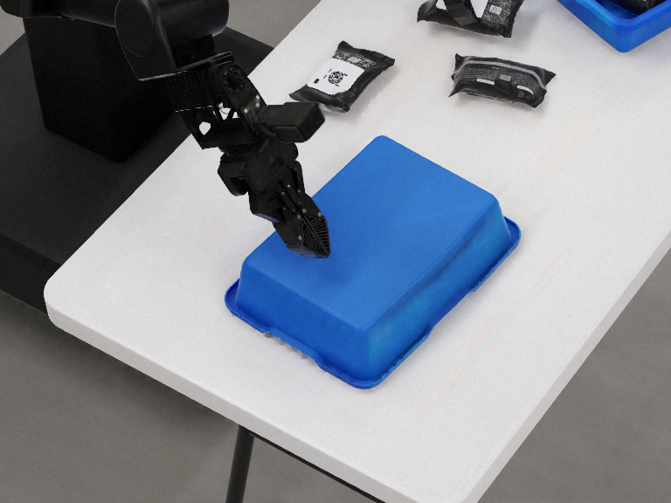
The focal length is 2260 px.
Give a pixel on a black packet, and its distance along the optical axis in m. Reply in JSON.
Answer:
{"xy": [335, 79], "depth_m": 2.987}

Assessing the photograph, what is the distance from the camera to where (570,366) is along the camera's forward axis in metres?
2.700

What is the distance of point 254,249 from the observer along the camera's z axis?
2.839 m

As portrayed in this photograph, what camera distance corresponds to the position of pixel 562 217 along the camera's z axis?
284.6 centimetres

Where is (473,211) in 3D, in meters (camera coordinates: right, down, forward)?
(0.168, -0.048, 2.752)

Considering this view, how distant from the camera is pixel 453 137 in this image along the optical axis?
2948 mm

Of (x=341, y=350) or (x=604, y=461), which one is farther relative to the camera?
(x=604, y=461)

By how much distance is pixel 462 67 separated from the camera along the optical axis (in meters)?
2.991

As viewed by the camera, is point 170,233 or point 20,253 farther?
point 20,253

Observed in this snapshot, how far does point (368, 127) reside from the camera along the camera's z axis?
2.969 meters

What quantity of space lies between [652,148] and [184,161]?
606mm

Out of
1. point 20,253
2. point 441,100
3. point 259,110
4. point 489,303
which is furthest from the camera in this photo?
point 20,253

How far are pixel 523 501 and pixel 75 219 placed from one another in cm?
81.6

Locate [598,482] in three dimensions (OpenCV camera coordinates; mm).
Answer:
(406, 357, 3490)

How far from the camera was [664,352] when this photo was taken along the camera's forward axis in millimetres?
3649

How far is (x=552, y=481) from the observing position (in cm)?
349.6

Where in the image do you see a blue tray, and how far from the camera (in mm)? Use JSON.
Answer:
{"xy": [352, 299], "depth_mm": 2671}

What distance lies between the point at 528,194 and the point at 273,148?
42.7cm

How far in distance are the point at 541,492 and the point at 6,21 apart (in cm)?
145.5
